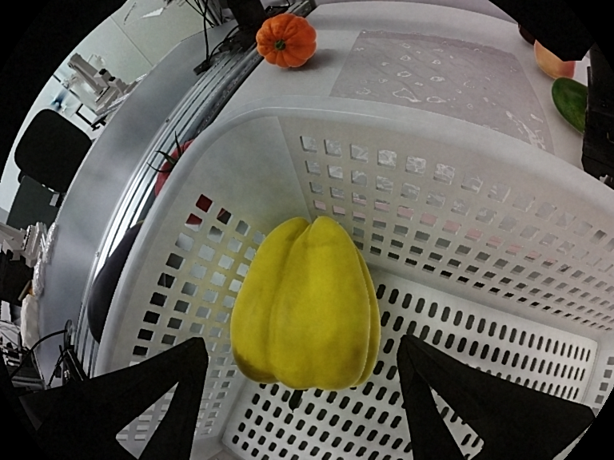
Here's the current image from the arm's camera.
- Need the farther of the yellow bell pepper at (318,278) and the orange pumpkin at (281,49) from the camera.
= orange pumpkin
- Which of the point at (199,309) and the white plastic basket at (262,153) is the camera farther from?
= point at (199,309)
- What's the z-distance of the point at (347,231) from the camera in centimeters? A rough figure will do. Number only.
= 14
- So how far away from us is the point at (488,283) in this picture in centimeters? A rough figure will do. Number only.
= 11
- Which is more close to camera, the point at (353,303) or the point at (203,251)?
= point at (353,303)
